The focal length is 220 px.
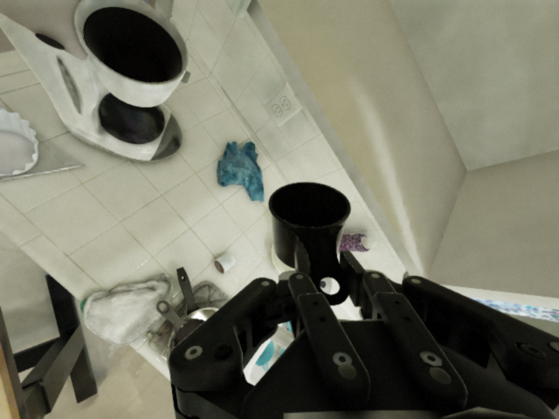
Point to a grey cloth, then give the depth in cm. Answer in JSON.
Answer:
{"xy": [129, 319], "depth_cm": 50.1}

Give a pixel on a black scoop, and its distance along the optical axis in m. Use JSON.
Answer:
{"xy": [313, 209], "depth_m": 0.261}

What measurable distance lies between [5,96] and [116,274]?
1.399ft

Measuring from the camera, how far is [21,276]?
3.435 feet

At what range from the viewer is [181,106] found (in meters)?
0.65

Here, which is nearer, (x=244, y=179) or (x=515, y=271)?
(x=515, y=271)

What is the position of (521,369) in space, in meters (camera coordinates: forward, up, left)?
(0.070, -0.050, -0.075)

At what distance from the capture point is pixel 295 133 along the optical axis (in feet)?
2.13

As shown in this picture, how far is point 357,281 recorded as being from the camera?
0.422ft

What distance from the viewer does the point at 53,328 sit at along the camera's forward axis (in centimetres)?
107.8

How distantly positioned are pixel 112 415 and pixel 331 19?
1.80 metres

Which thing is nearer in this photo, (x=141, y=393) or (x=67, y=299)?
(x=67, y=299)

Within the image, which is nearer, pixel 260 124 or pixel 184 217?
pixel 184 217

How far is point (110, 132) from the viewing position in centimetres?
50.0

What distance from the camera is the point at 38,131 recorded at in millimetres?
477

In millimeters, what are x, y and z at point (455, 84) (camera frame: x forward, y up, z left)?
(366, 204, -287)

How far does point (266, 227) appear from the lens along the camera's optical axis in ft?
2.44

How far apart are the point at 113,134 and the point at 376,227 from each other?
72.0 centimetres

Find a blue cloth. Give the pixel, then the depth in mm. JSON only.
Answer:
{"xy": [235, 164], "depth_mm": 668}

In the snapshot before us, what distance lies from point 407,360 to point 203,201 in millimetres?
635
